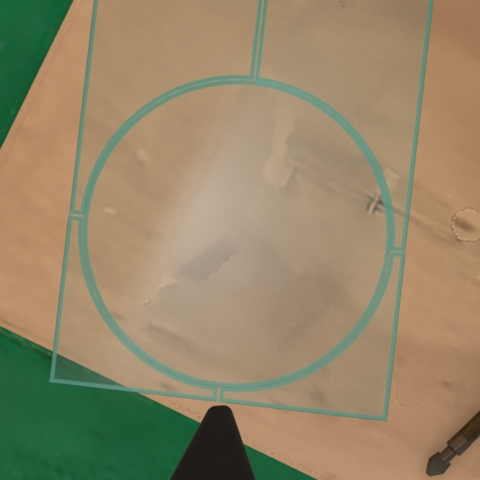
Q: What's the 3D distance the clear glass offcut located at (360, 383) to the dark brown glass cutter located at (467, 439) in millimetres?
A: 66 millimeters
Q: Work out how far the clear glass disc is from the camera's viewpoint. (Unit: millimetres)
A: 277 millimeters
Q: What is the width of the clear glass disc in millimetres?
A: 182 millimeters
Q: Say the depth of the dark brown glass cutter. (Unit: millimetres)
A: 268 millimeters
